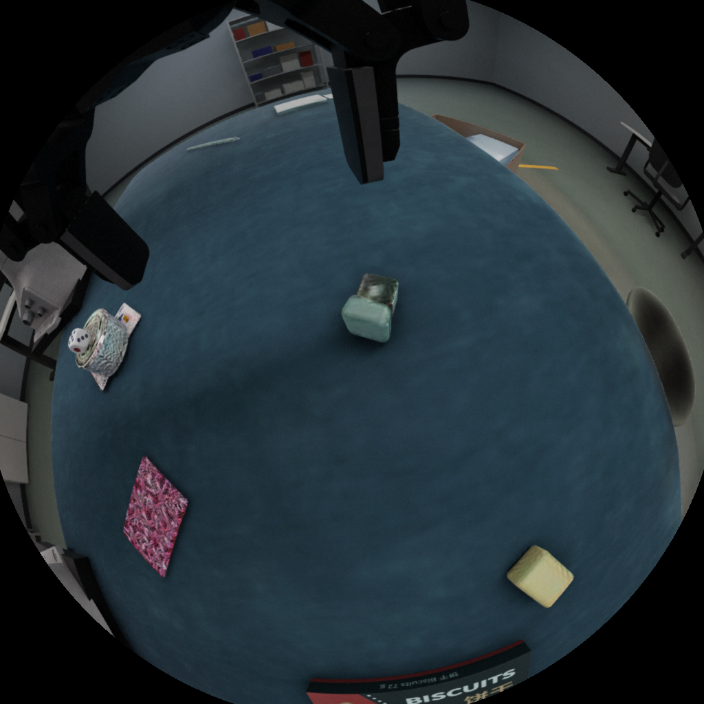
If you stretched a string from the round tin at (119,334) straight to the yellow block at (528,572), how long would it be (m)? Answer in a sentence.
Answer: The distance separating the round tin at (119,334) and the yellow block at (528,572) is roughly 0.347 meters.
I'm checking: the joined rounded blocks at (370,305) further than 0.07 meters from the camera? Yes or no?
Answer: Yes.
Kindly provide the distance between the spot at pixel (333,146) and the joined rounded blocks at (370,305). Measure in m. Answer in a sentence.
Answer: The estimated distance from the joined rounded blocks at (370,305) to the spot at pixel (333,146) is 0.272 meters.
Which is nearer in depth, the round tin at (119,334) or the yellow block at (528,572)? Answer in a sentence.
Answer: Between the round tin at (119,334) and the yellow block at (528,572), the lens is nearest to the yellow block.
